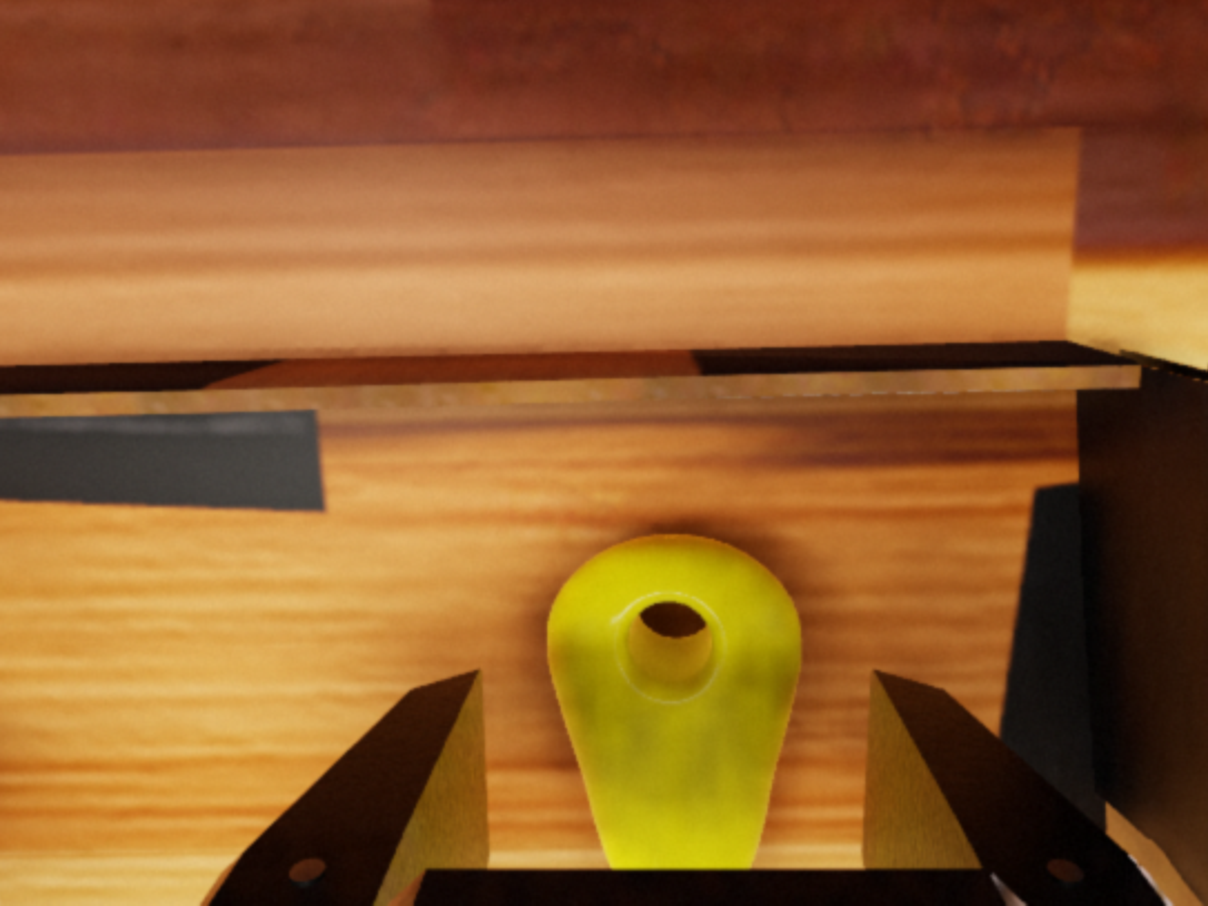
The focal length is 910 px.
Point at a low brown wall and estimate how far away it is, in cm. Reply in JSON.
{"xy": [165, 386], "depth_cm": 9.9}
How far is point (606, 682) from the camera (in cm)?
11.1
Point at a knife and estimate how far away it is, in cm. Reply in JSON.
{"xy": [704, 724], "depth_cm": 11.0}
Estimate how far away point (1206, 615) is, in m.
0.097
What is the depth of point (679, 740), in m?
0.110
